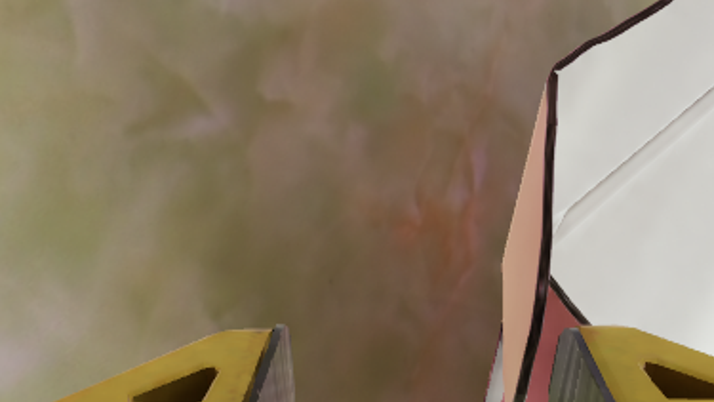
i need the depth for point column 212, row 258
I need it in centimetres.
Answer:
I'd estimate 21.5 centimetres.
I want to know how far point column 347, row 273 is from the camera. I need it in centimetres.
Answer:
Roughly 23.5 centimetres.
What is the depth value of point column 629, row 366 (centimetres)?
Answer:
Depth: 8.0 centimetres.
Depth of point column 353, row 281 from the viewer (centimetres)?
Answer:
Its depth is about 23.6 centimetres.
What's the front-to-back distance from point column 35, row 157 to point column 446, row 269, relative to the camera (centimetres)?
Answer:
6.0 centimetres behind.
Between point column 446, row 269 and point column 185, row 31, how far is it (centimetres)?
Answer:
Roughly 8.7 centimetres.
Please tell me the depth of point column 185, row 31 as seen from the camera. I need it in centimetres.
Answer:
Maybe 21.4 centimetres.
